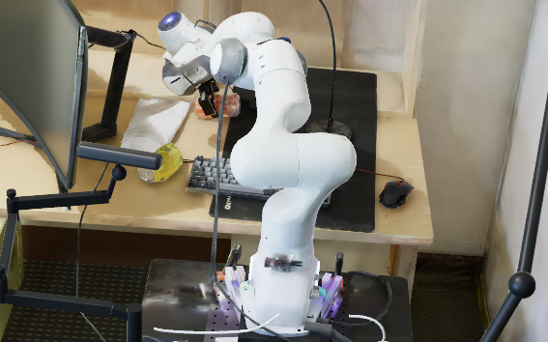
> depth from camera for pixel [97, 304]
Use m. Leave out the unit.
2.31
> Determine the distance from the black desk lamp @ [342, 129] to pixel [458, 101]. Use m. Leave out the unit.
0.57
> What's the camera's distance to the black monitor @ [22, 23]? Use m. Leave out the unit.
2.93
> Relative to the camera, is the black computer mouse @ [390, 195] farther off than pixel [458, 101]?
no
